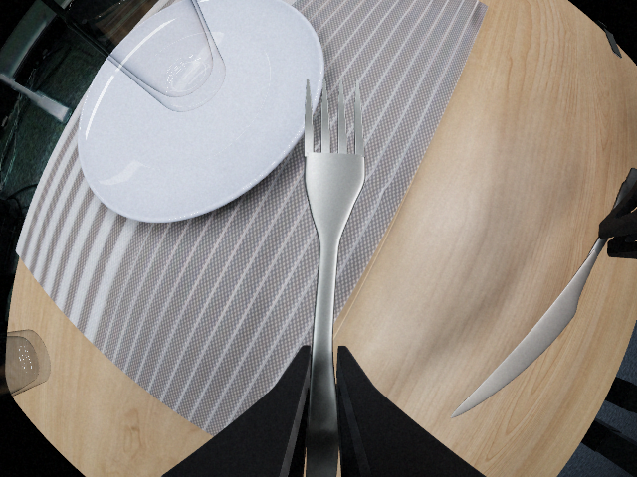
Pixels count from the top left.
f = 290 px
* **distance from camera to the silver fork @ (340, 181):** 10.9 centimetres
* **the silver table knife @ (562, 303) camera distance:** 12.3 centimetres
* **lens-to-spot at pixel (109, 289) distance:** 17.9 centimetres
